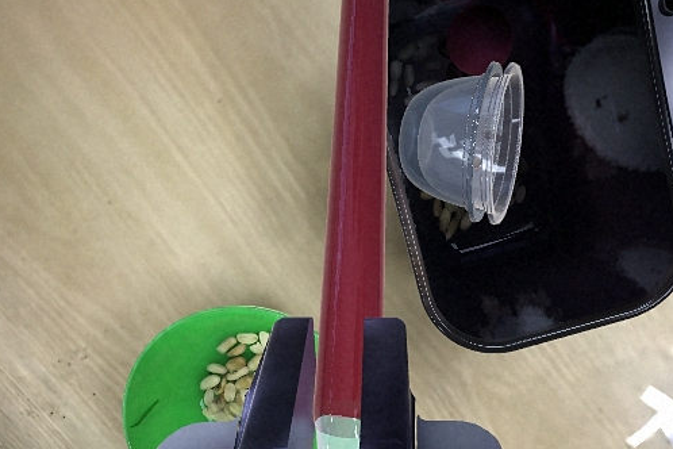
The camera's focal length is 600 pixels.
<question>how far left-right is the green bowl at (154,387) relative to the hand
Options: 158 mm to the right | 158 mm to the left</question>
<answer>158 mm to the left</answer>
<question>The dark red ball vs. the clear plastic cup — which is nearer the gripper?
Options: the clear plastic cup | the dark red ball</question>
<answer>the clear plastic cup</answer>
<question>Give the depth of the green bowl relative to the camera.
Options: 412 mm | 766 mm | 1425 mm | 221 mm</question>
<answer>412 mm</answer>
